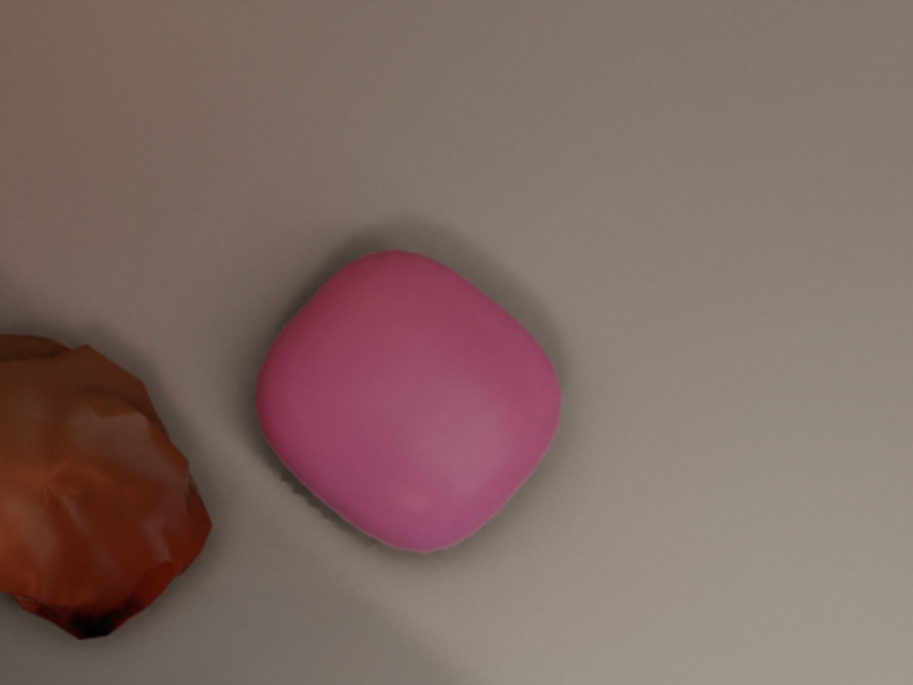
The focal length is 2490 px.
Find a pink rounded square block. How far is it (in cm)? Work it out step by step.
Pixel: (393, 436)
Edges: (303, 307), (513, 494)
Apparent size = √((513 - 303)² + (494 - 307)²) = 281 px
True size ≈ 7.8 cm
Distance = focal length · true size / apparent size = 2490 · 7.8 / 281 = 69.1 cm
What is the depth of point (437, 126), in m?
0.73
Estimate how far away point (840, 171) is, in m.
0.74
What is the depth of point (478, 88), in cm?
73.7
